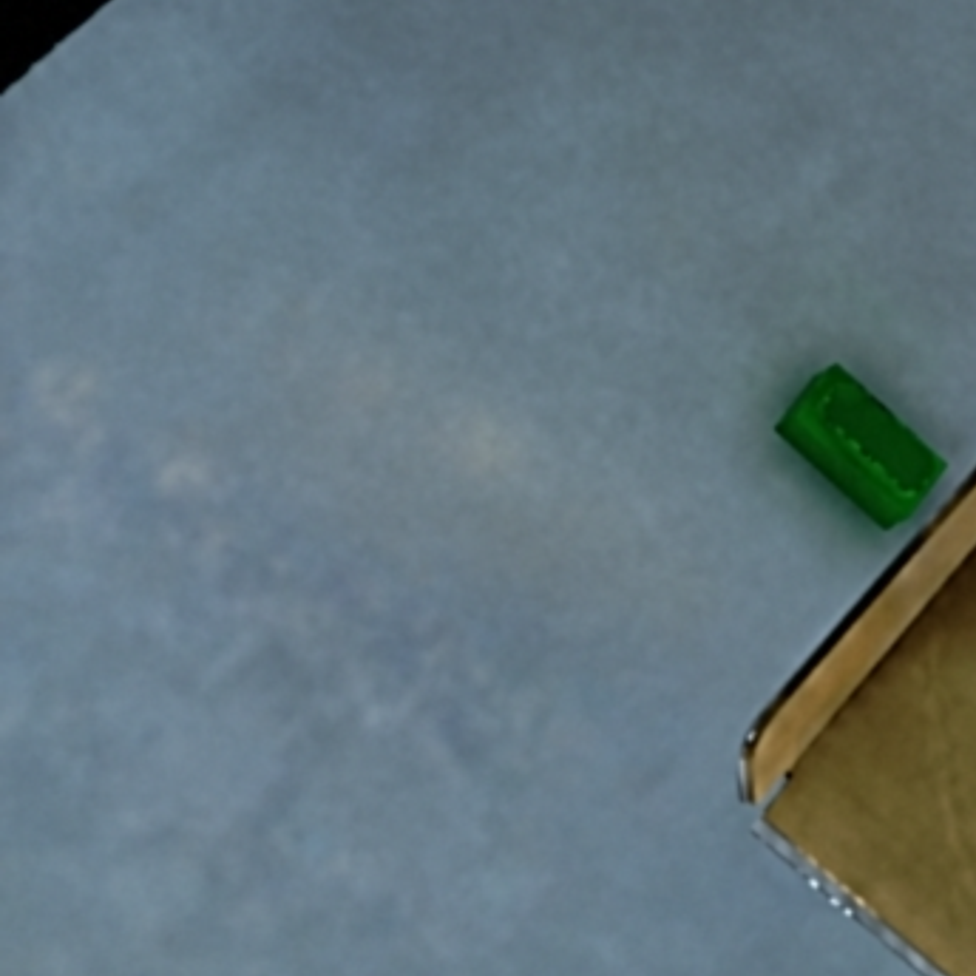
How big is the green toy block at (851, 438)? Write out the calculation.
Physical size ≈ 3.3 cm
Opposite edges: (800, 391), (921, 502)
Size in pixels = √((921 - 800)² + (502 - 391)²) = 164 px
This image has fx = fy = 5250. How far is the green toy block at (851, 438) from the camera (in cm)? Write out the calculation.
Depth = focal length · physical size / size in pixels = 5250 · 3.3 / 164 = 105.6 cm
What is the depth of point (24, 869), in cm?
97.0
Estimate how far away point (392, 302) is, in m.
1.029
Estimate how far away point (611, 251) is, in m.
1.052
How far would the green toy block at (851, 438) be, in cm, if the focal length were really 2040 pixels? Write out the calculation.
Depth = focal length · physical size / size in pixels = 2040 · 3.3 / 164 = 41.0 cm
